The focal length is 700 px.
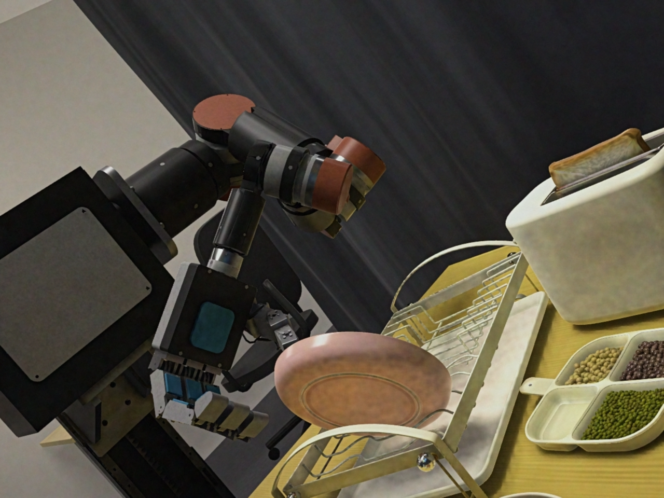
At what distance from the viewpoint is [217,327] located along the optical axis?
2.882ft

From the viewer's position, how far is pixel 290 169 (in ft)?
2.91

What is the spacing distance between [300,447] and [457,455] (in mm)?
179

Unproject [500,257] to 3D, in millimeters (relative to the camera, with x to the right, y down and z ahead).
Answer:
(316, 16, 1320)

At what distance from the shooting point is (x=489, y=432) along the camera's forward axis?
78.7 centimetres

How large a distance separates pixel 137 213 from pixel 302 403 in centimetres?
49.4

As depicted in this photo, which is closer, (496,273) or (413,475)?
(413,475)

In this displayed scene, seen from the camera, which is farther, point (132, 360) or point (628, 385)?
point (132, 360)

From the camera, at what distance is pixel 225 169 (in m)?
1.30

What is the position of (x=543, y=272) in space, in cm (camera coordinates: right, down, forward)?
(25.9, 2.9, 86.2)

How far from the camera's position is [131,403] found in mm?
1285

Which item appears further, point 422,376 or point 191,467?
point 191,467

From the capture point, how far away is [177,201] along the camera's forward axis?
1220mm

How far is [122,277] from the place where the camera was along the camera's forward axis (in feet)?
3.62

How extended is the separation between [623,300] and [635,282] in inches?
1.20

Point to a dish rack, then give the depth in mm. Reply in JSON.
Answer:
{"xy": [427, 461], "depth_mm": 687}

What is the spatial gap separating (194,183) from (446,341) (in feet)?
1.74

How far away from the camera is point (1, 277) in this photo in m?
1.01
